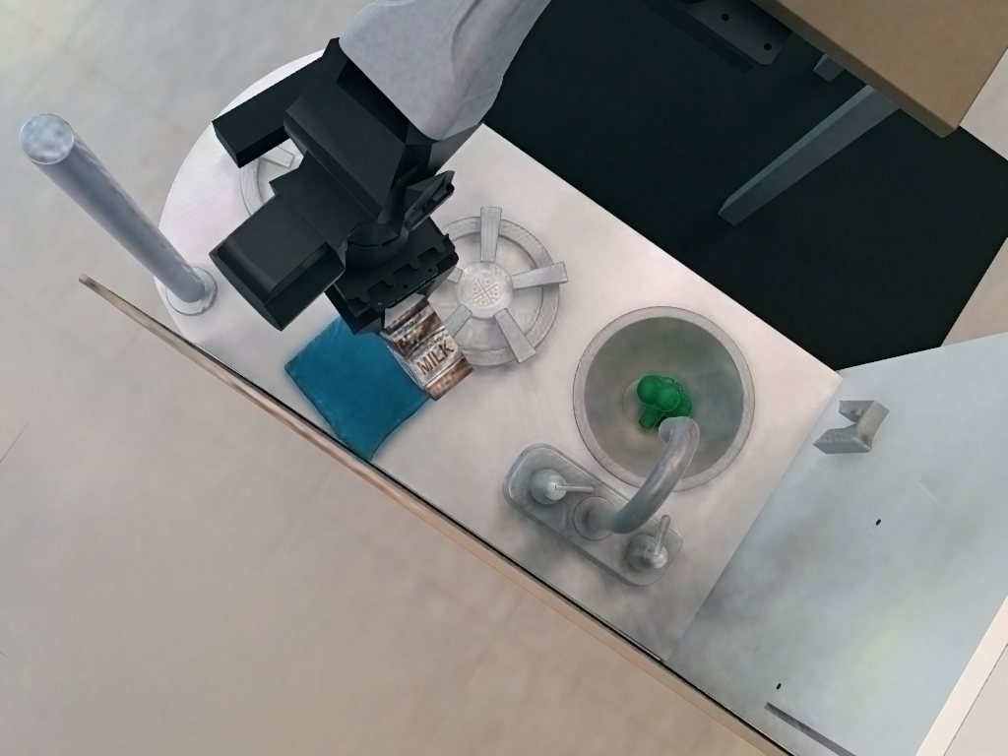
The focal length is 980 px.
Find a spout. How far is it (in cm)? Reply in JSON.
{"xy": [662, 476], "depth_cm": 66.7}
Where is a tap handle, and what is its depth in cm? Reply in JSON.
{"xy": [639, 556], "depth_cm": 78.3}
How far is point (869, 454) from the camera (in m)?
0.714
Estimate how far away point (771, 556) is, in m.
0.758
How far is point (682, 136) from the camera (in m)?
1.379
